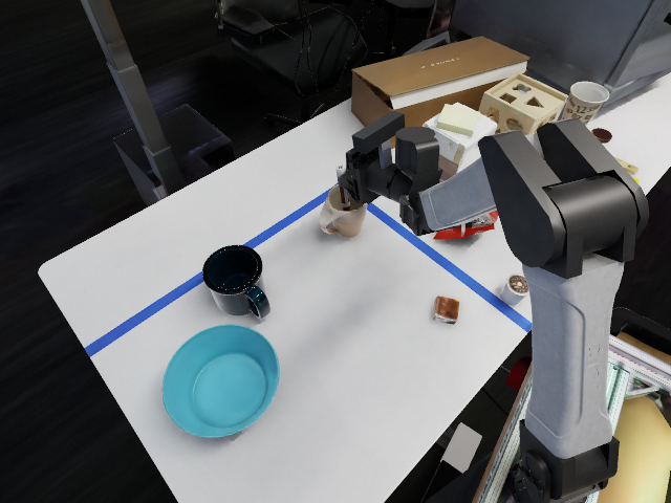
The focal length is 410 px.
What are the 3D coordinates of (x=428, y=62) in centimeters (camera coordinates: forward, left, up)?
(105.5, -23.9, 48.7)

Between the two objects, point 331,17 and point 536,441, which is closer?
point 536,441

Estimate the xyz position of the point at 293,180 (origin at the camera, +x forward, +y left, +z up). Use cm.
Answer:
(98.2, 10.2, 17.0)

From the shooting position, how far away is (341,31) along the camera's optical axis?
73.27 inches

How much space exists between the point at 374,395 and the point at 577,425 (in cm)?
34.0

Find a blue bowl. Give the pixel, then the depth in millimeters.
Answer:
[220,363], 700 millimeters

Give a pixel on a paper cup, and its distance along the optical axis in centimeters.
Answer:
(579,102), 101.8 centimeters

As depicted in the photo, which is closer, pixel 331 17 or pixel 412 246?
pixel 412 246

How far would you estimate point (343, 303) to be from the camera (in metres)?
0.78

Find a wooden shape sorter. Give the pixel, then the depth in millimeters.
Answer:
(549,105), 952 millimeters

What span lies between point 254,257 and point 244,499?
0.37m

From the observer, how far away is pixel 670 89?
4.054 ft

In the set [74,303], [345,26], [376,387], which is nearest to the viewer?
[376,387]

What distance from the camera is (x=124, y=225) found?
0.89m

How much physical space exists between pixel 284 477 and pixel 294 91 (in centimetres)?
141.4

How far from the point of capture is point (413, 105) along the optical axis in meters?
0.97

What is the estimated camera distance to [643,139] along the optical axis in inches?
42.81

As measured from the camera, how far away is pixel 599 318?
351 millimetres

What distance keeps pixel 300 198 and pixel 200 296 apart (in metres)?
0.32

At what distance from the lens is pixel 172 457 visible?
0.61 meters

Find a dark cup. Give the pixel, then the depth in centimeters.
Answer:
(225,282), 79.2 centimeters
